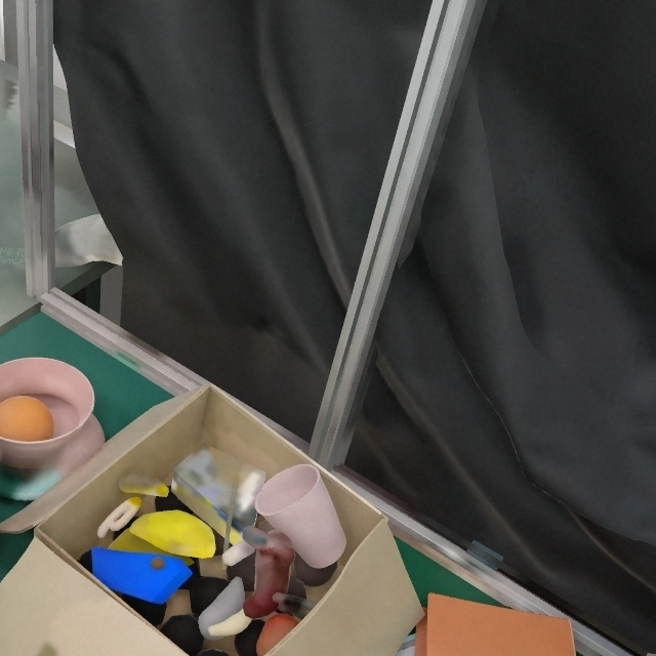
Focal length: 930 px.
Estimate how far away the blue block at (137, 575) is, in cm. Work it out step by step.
Real span ≈ 8.9 cm
Edge pixels: (92, 569), (183, 582)
Span in the image = √((183 − 92)² + (582 − 569)²) = 92 px
Depth = focal length × real span / span in the image = 930 × 8.9 / 92 = 90.0 cm
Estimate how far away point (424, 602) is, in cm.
101.7
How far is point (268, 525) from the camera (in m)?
1.011
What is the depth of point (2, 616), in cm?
84.5
